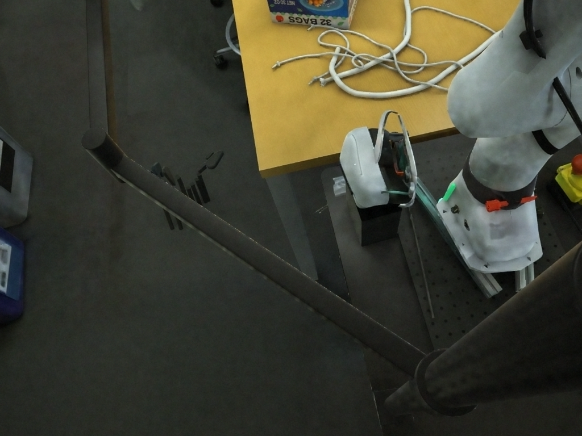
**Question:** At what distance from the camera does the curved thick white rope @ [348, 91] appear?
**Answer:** 1.129 metres

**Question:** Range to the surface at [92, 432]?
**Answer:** 1.811 metres

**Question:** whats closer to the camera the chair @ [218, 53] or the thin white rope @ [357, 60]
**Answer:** the thin white rope

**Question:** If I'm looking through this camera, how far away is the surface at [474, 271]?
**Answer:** 0.846 metres

